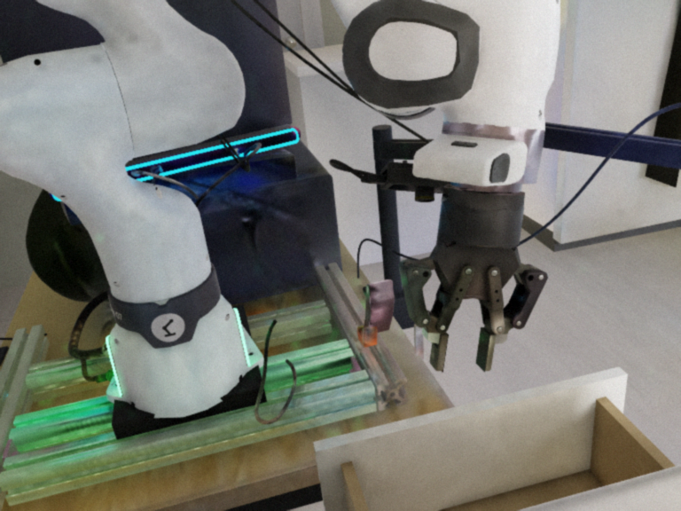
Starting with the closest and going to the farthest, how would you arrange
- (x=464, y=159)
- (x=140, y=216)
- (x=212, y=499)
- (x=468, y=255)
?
(x=464, y=159) < (x=468, y=255) < (x=140, y=216) < (x=212, y=499)

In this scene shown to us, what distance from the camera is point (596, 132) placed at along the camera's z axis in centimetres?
65.7

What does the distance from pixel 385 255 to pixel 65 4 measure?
54.8cm

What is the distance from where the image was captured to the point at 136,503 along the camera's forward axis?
64.1 centimetres

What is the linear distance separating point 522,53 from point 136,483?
57.9 cm

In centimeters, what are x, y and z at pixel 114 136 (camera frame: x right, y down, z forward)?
(-20.5, -10.8, 55.4)

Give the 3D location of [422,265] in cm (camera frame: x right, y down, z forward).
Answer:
(7.3, 0.9, 54.6)

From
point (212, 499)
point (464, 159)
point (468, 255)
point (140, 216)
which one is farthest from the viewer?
point (212, 499)

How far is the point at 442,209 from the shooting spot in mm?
546

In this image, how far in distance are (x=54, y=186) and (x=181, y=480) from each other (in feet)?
1.106

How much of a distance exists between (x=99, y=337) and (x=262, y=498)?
16.90 inches

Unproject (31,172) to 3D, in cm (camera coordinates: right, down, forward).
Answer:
(-27.7, -7.4, 54.7)

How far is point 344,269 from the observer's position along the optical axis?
3.523ft

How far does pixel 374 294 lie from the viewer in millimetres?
725

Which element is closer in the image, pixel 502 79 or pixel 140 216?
pixel 502 79

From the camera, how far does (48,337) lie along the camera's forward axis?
3.157 feet

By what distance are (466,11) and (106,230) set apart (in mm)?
385

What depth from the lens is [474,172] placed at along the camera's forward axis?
0.461 metres

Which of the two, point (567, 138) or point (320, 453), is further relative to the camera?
point (567, 138)

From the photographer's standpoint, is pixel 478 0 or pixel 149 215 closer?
pixel 478 0

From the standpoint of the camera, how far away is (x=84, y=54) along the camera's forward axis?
0.547 meters

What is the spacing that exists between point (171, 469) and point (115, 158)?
0.349 m

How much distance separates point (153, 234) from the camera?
600 millimetres
